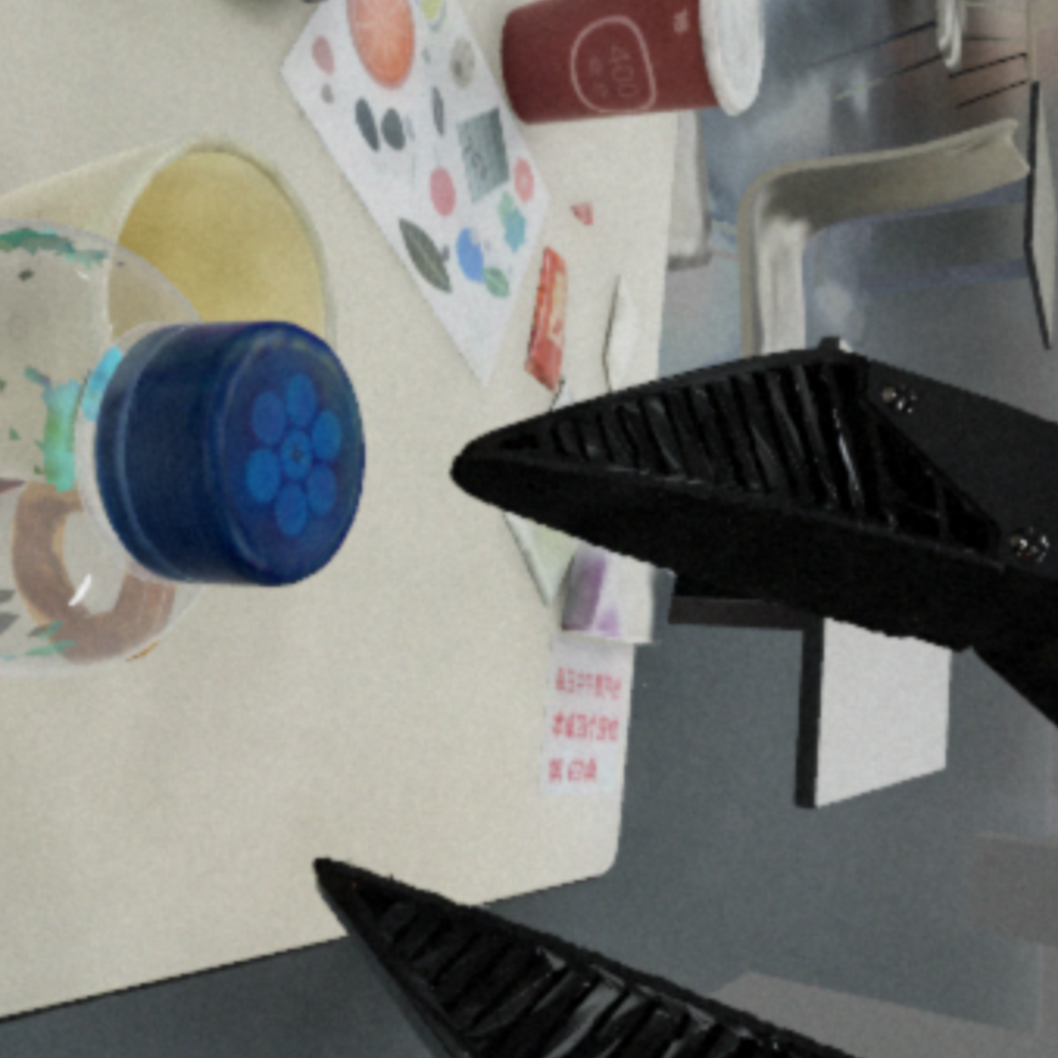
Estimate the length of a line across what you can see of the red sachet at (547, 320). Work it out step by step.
Physical size ≈ 8.3 cm
Endpoints: (541, 383), (554, 249)
Size in pixels = sqrt((554 - 541)^2 + (383 - 249)^2) = 135 px
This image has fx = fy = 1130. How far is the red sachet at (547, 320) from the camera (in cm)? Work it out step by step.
Distance = focal length * physical size / size in pixels = 1130 * 8.3 / 135 = 69.5 cm
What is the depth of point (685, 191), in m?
1.79
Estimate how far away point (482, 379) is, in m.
0.62
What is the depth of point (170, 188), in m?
0.31
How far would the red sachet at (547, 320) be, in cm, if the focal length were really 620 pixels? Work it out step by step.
Distance = focal length * physical size / size in pixels = 620 * 8.3 / 135 = 38.1 cm
